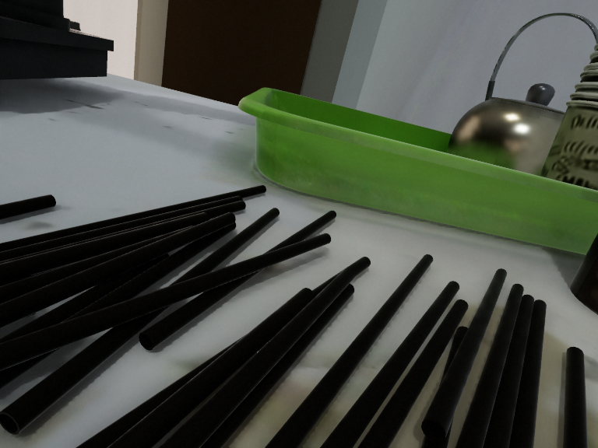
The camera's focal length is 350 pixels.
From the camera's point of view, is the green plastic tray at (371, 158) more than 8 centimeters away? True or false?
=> True.
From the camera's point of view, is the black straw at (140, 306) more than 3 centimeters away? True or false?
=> True.
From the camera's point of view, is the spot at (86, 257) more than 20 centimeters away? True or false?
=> False.
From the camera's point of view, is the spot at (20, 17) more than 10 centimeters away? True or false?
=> True.
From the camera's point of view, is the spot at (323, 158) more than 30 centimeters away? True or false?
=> False.
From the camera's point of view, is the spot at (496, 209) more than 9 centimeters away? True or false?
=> True.
